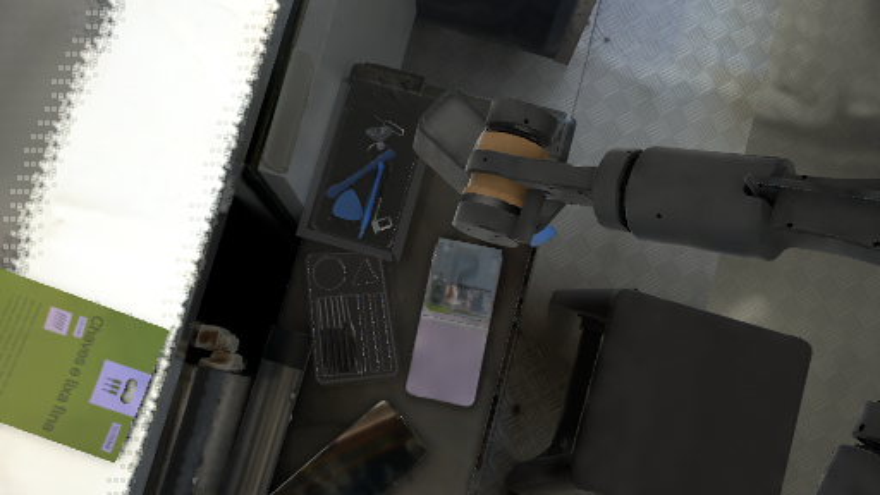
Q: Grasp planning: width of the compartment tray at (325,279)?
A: 8.4 cm
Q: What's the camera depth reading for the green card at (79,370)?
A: 76.0 cm
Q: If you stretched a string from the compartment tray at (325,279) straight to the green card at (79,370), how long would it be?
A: 31.1 cm
